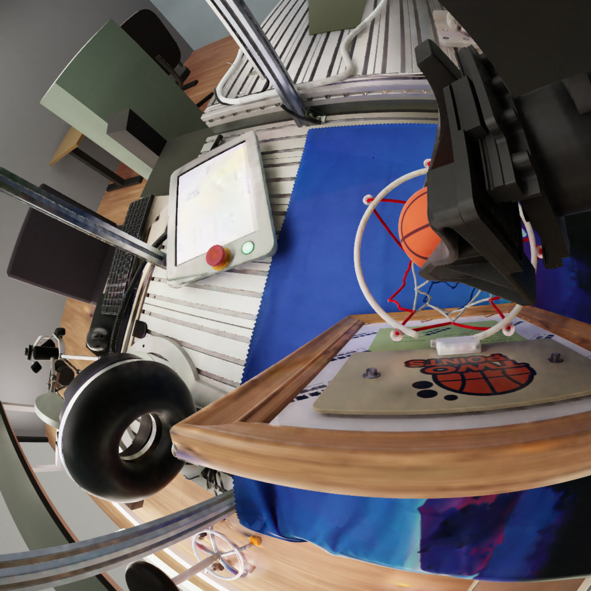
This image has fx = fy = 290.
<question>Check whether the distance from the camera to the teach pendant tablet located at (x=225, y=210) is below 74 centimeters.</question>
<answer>yes</answer>
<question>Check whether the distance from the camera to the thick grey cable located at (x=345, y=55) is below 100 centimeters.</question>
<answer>yes</answer>
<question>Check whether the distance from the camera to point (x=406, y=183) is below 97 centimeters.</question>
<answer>yes</answer>
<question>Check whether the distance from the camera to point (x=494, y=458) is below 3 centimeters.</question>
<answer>no</answer>
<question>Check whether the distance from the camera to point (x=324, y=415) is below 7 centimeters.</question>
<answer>no</answer>
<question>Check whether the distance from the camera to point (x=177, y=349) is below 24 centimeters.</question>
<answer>no</answer>
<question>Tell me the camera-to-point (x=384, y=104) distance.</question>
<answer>~49.2 centimeters</answer>
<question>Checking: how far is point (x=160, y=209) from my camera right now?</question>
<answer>~70.8 centimeters</answer>
